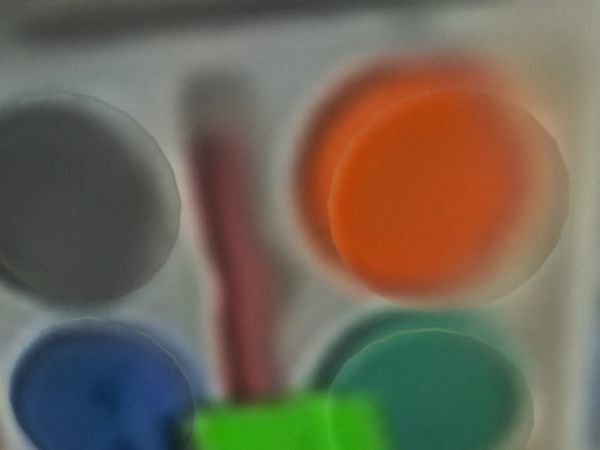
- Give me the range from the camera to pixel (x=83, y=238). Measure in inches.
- 2.4 inches
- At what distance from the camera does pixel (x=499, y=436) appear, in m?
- 0.067 metres
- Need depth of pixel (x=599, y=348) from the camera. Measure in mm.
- 63 millimetres
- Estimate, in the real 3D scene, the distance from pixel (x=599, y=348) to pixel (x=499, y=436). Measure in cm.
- 1.4 centimetres
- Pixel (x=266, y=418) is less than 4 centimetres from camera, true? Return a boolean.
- False
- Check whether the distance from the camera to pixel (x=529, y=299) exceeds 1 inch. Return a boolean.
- True
